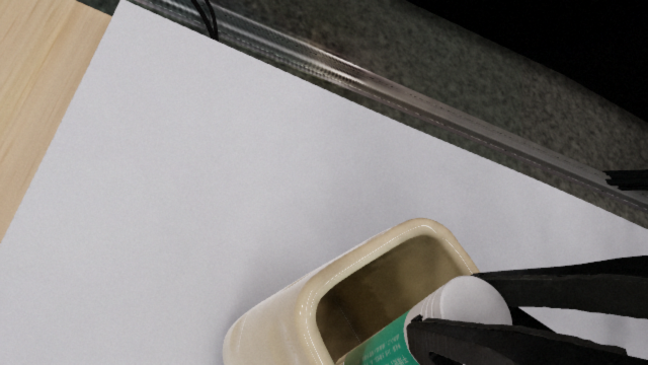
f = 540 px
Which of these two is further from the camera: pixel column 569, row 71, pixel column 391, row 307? Pixel column 569, row 71.
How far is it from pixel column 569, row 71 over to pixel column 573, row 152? 221 millimeters.
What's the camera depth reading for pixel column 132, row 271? 266 millimeters.
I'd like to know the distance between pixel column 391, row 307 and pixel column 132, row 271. 128 millimeters.
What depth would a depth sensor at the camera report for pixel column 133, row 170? 284 millimeters.
